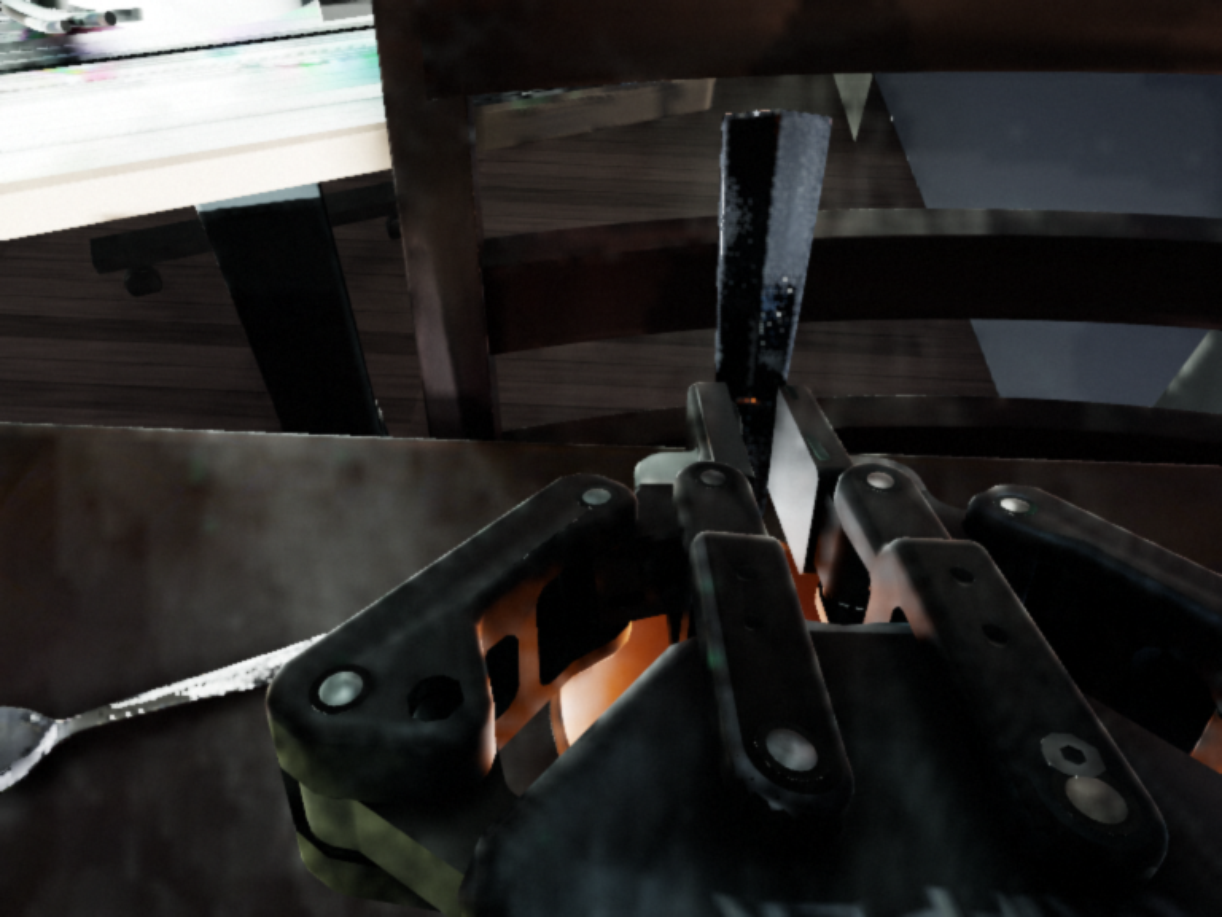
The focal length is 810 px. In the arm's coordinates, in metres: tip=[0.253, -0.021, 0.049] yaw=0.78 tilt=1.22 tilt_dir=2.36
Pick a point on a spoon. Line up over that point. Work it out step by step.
Spoon: pixel (18, 758)
Spot straight below the gripper: (691, 675)
Offset right in the image ≈ -0.195 m
Offset up in the image ≈ -0.029 m
Image right, in the arm's axes = (cos(yaw), sin(yaw)) = (cos(0.78), sin(0.78)) = (0.711, 0.703)
Image up, in the arm's axes = (-sin(yaw), cos(yaw)) = (-0.703, 0.711)
Move = offset right × image right + offset up × image up = -0.195 × (0.711, 0.703) + (-0.029) × (-0.703, 0.711) = (-0.118, -0.158) m
Goal = tip + move = (0.253, -0.021) + (-0.118, -0.158) = (0.135, -0.179) m
Length of the move = √((-0.118)² + (-0.158)²) = 0.197 m
Lined up already (within 0.02 m)? 0.197 ≥ 0.02, so no
